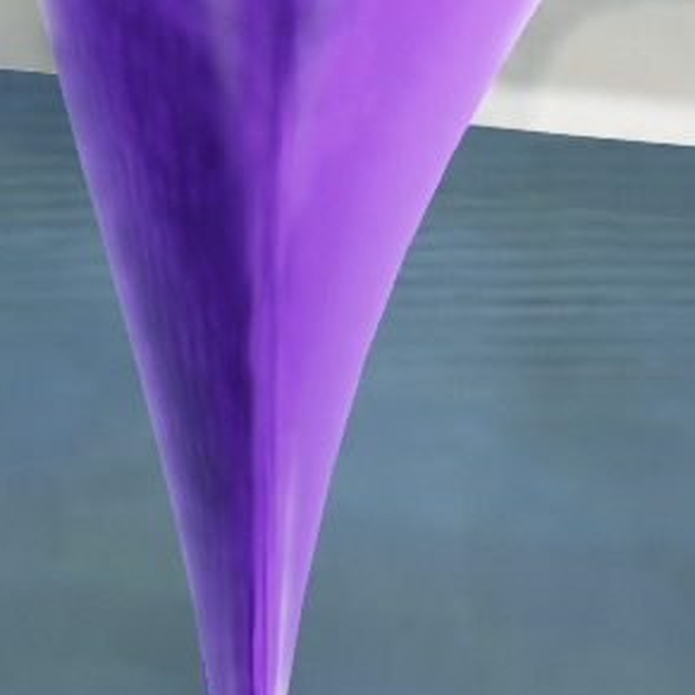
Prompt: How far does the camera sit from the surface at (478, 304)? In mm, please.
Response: 414mm

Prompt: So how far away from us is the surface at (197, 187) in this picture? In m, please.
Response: 0.076m

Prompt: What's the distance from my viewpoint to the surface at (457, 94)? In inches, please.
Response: 3.5in

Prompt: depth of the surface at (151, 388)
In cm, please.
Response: 9.1cm

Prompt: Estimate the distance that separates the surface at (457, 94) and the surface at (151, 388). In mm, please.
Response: 28mm

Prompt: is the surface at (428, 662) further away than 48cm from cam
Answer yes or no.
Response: no

